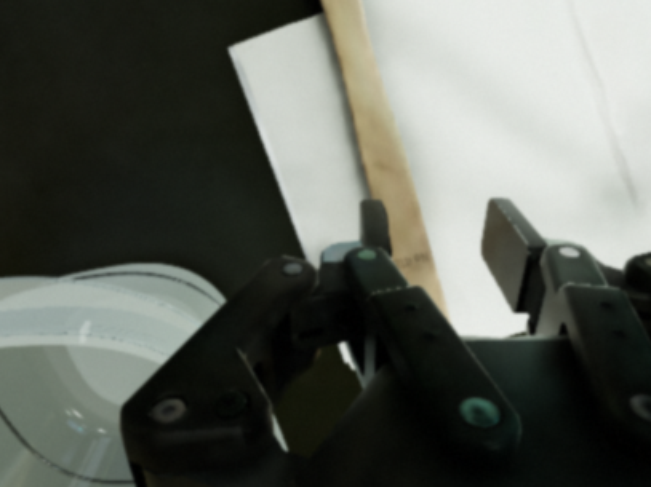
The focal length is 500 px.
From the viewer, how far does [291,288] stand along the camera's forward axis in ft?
0.366

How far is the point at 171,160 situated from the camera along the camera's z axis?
0.209 metres

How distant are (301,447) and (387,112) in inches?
7.80

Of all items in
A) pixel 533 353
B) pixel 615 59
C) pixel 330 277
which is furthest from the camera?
pixel 615 59

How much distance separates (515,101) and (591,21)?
0.120 feet

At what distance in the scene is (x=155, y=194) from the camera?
216 millimetres

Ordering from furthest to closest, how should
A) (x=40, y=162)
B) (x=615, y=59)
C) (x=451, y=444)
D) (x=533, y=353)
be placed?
(x=40, y=162) → (x=615, y=59) → (x=533, y=353) → (x=451, y=444)

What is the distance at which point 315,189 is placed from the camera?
21.3cm

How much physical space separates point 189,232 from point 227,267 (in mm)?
24

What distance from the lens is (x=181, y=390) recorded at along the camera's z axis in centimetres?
8.3

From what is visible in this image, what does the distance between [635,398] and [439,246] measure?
0.504 feet

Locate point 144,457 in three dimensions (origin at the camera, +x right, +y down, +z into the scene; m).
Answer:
(-0.028, 0.034, 0.078)

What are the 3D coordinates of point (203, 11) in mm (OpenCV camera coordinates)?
(-44, -84, 184)

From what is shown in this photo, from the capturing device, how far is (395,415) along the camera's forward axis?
81 mm

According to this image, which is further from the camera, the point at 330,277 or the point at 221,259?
the point at 221,259

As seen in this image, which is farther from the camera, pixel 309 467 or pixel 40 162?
pixel 40 162

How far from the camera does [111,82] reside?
0.195 meters

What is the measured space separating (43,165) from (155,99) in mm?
57

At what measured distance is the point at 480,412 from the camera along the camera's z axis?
0.071m

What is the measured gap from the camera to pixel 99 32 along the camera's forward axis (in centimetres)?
18.8

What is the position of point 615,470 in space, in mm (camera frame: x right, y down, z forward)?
(41, 33, 70)

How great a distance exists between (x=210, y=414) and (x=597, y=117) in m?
0.192

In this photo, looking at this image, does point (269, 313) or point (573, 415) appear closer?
point (573, 415)
